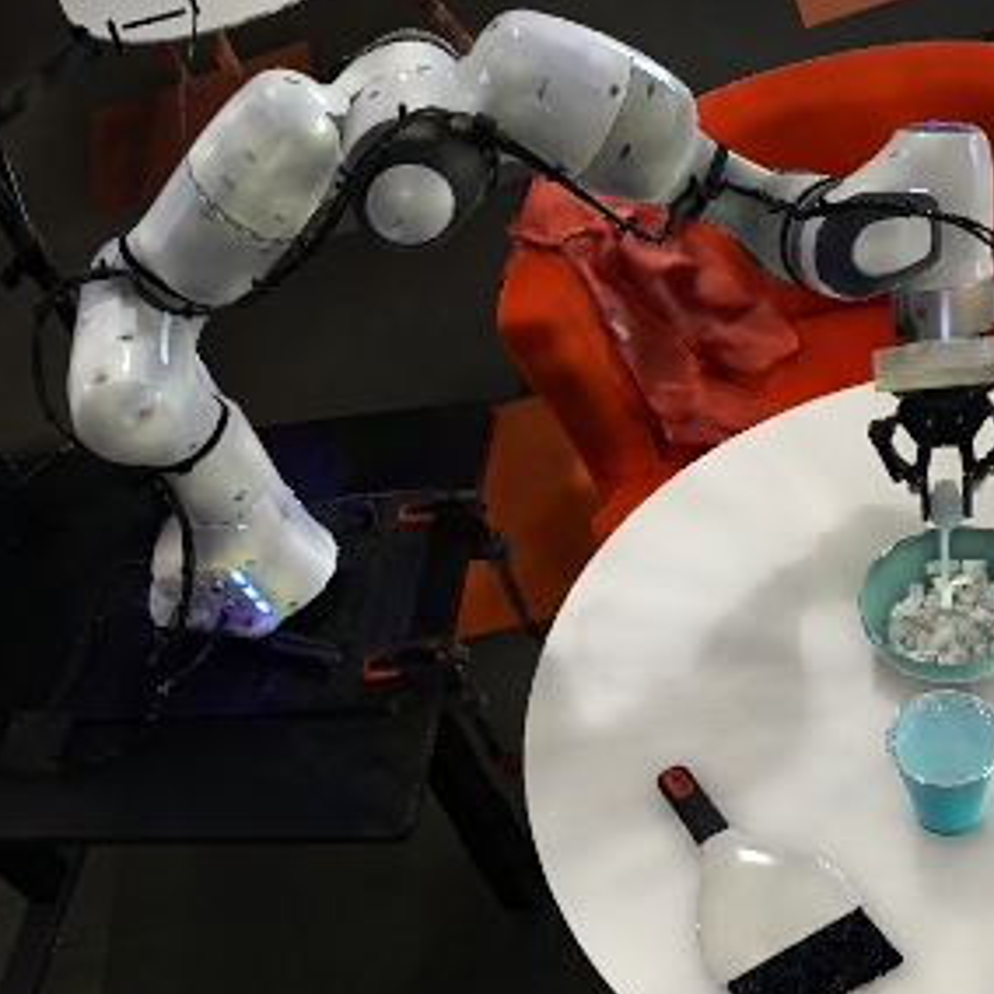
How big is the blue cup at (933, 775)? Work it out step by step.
True size ≈ 12.1 cm
Opposite edges: (918, 822), (961, 693)
Apparent size = √((961 − 918)² + (822 − 693)²) = 136 px
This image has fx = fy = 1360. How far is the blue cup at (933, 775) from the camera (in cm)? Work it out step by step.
Depth = focal length × true size ÷ apparent size = 1360 × 12.1 ÷ 136 = 121.0 cm
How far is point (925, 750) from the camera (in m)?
1.227
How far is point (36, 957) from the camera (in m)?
2.317
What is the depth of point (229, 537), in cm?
138.5
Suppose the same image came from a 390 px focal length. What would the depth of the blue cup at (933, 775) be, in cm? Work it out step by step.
Depth = focal length × true size ÷ apparent size = 390 × 12.1 ÷ 136 = 34.7 cm
